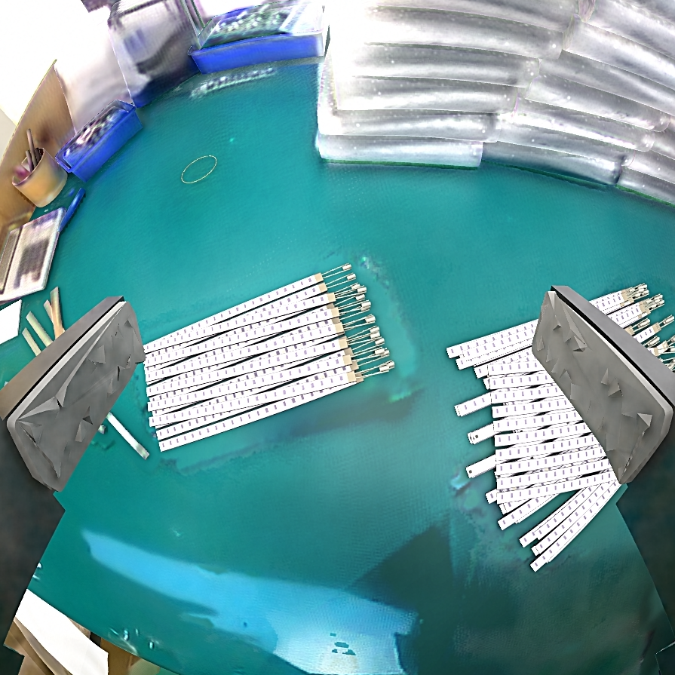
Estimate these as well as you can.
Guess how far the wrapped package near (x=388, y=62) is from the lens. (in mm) 290 mm
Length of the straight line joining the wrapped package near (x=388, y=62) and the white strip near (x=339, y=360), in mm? 301 mm
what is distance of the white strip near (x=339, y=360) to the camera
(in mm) 354 mm
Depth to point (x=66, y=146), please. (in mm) 491 mm
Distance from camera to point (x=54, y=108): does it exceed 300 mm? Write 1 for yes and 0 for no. 1
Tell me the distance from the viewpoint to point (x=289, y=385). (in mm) 355 mm
